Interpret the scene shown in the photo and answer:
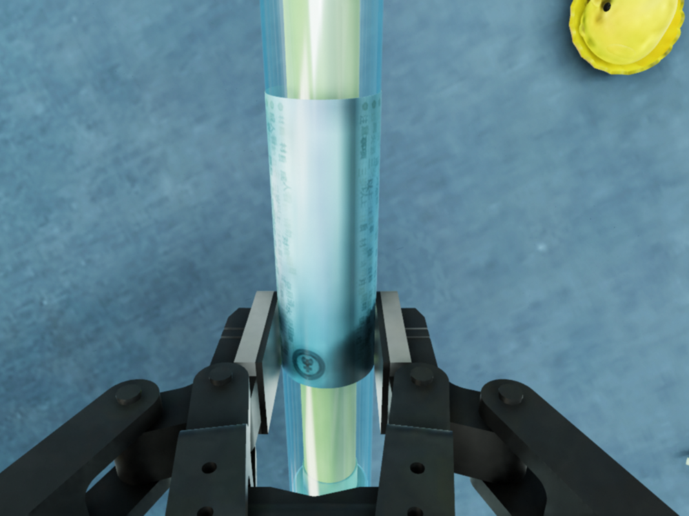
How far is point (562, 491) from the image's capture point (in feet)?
0.314

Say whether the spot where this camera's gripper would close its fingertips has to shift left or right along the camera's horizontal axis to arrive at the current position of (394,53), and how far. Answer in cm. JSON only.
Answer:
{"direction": "right", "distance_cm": 2.9}

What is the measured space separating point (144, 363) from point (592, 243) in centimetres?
23.2

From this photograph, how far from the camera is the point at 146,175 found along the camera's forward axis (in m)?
0.266

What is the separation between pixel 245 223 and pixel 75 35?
0.385ft

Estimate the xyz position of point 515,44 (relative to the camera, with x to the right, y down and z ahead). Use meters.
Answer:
(0.080, -0.100, 0.256)

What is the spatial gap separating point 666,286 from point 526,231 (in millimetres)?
75

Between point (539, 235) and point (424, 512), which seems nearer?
point (424, 512)

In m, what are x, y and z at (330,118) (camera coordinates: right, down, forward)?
(-0.003, -0.031, 0.121)

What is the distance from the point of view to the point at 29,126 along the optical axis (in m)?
0.263

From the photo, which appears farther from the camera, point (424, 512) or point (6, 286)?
point (6, 286)

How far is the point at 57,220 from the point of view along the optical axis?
269 mm

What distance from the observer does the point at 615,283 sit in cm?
27.1

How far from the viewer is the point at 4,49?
25.8 centimetres

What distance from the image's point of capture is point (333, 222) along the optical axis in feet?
0.432

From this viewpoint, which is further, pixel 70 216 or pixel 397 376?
pixel 70 216

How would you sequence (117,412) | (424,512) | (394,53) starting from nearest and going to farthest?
1. (424,512)
2. (117,412)
3. (394,53)

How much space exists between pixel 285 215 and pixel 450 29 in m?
0.168

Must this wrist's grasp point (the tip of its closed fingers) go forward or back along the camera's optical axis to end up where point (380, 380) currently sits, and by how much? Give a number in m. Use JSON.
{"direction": "back", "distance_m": 0.021}

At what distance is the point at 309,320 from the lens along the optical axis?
14.4 cm

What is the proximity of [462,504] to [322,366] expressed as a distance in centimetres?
18.3

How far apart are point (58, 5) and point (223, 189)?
0.370 feet

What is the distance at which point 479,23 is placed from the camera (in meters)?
0.255

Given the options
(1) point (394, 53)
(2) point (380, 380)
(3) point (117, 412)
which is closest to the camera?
(3) point (117, 412)

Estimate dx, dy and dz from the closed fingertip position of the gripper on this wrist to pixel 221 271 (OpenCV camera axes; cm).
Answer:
(-5.6, -1.4, 11.2)

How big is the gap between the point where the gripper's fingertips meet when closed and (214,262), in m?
0.128

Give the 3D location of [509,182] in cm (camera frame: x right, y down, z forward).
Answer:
(8.0, -3.6, 26.5)
